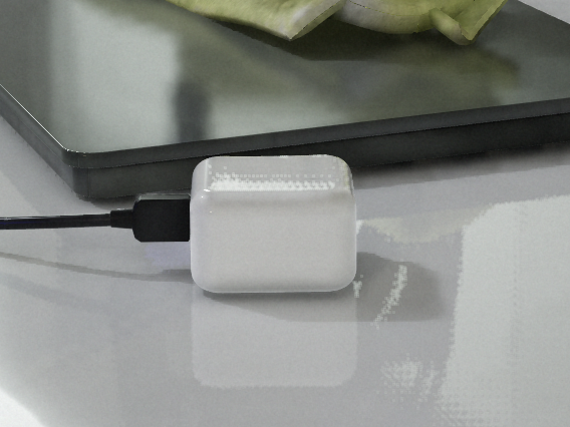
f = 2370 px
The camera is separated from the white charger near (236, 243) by 637 millimetres.
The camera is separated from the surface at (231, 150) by 739 millimetres.
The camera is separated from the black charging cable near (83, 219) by 666 millimetres.
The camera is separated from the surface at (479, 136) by 767 millimetres.
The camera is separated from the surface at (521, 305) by 634 millimetres.
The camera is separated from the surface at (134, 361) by 596 millimetres.
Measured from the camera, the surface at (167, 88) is 799 millimetres away.
